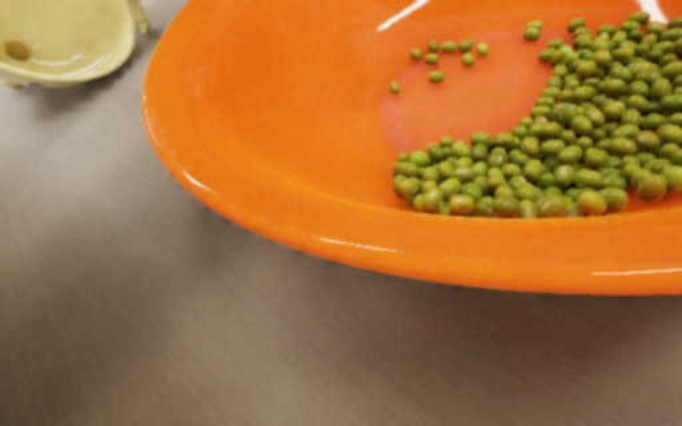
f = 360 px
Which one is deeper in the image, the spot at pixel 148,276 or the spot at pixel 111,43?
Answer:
The spot at pixel 111,43.
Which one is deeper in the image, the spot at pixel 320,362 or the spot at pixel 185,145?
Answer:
The spot at pixel 320,362.
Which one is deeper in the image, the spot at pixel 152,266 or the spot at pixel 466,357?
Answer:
The spot at pixel 152,266.
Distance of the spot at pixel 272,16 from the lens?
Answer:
12.4 centimetres.
